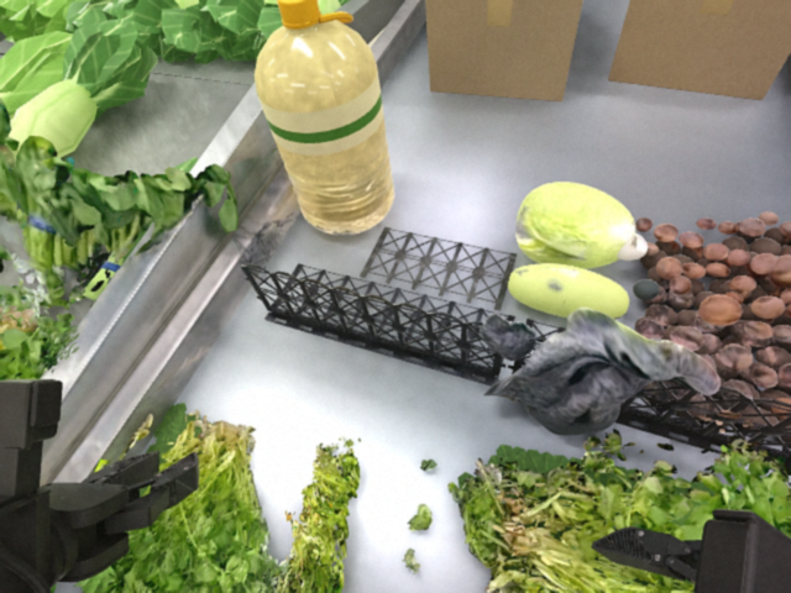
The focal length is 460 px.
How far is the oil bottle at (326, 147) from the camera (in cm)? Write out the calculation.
Actual size ~ 29.5 cm
Edge pixels: (309, 27), (339, 234)
Size in the image = sqrt((339 - 309)**2 + (234 - 27)**2) = 209 px
Distance = focal length * actual size / size in the image = 460 * 29.5 / 209 = 64.9 cm
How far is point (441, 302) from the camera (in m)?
0.69
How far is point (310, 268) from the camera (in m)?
0.75
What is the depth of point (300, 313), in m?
0.70
